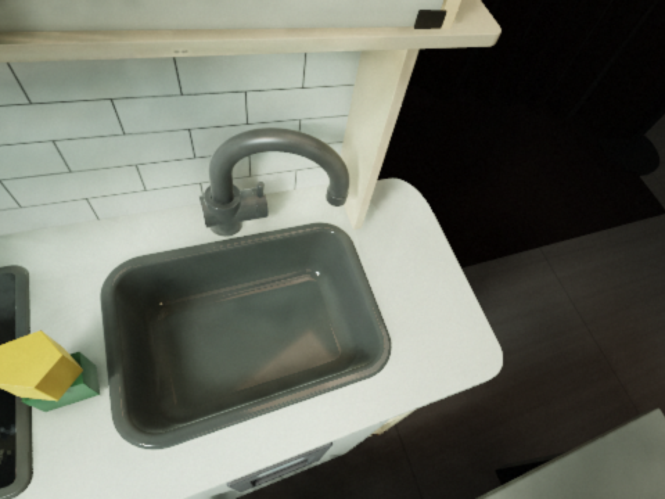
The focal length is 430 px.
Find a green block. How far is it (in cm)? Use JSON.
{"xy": [87, 383], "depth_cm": 33.1}
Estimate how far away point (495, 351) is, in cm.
45.7
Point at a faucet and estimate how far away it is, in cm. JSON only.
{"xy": [270, 139], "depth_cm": 35.2}
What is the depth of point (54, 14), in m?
0.18
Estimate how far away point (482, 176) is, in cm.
137.0
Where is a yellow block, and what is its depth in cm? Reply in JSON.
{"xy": [39, 372], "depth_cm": 28.4}
